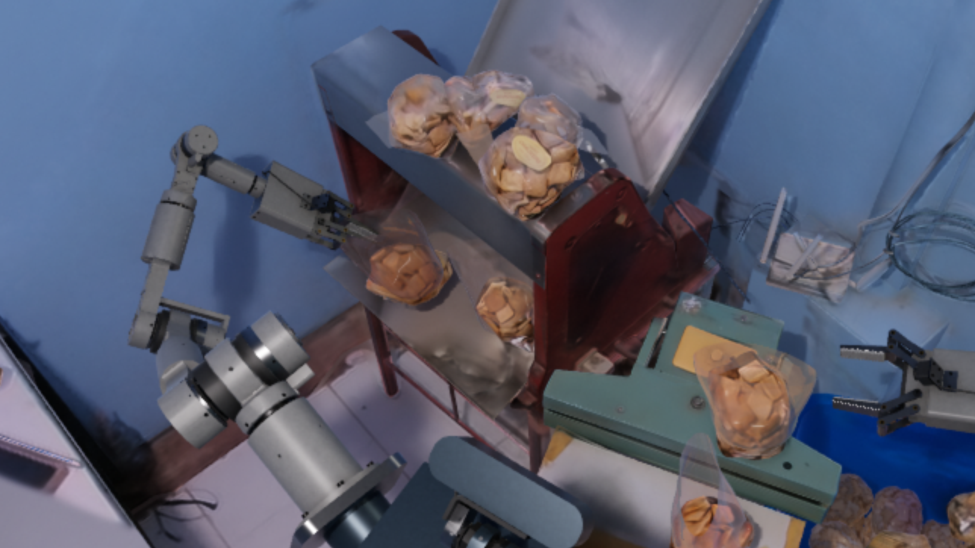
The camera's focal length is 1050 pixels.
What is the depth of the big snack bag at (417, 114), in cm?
161.2
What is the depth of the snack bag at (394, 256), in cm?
187.8
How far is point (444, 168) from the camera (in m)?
1.620
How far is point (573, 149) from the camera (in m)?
1.495
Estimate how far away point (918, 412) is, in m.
1.277
